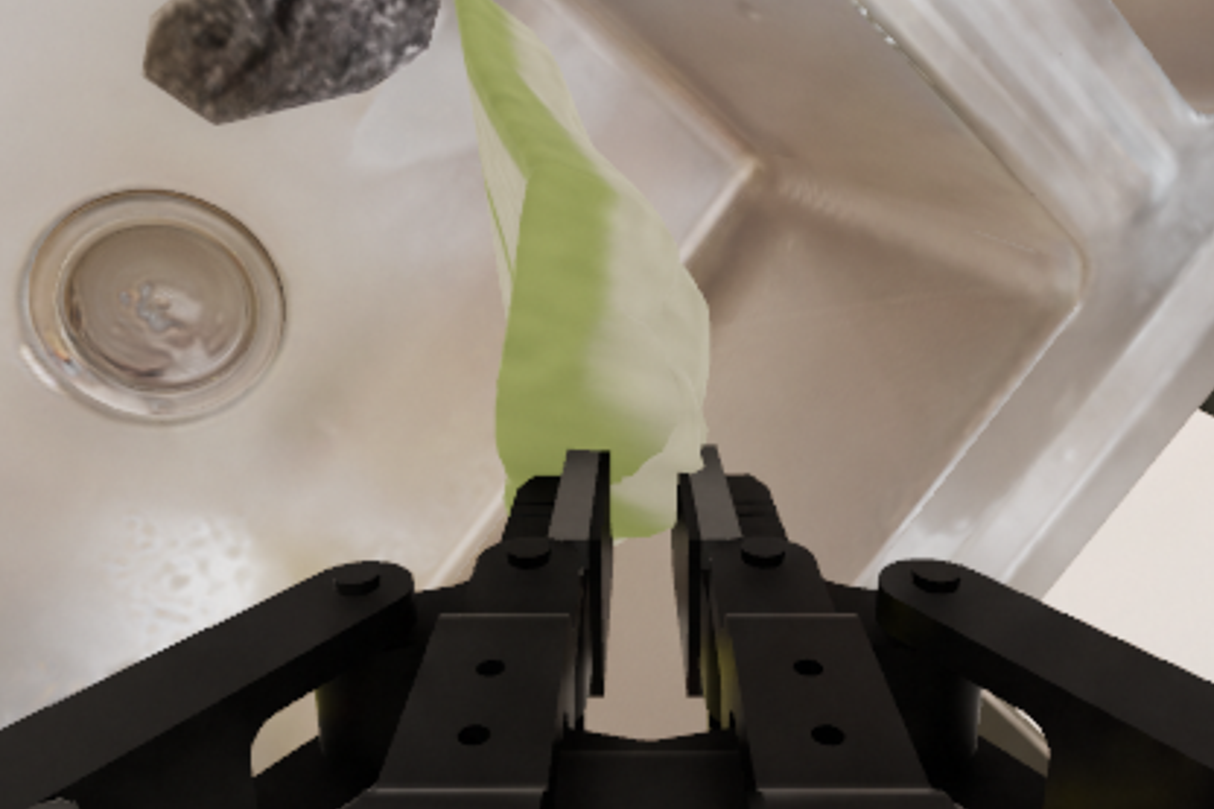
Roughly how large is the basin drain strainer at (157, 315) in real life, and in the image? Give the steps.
Physical span ≈ 8.5 cm
Endpoints: (157, 216), (157, 390)
Span in the image = 390 − 216 = 174 px
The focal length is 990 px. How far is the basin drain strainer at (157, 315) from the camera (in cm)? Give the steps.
Depth = focal length × physical span ÷ span in the image = 990 × 8.5 ÷ 174 = 48.4 cm
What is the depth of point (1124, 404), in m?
0.34
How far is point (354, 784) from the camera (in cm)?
10.6
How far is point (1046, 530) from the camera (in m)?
0.34
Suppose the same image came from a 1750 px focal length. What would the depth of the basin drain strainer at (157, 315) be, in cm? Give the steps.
Depth = focal length × physical span ÷ span in the image = 1750 × 8.5 ÷ 174 = 85.5 cm
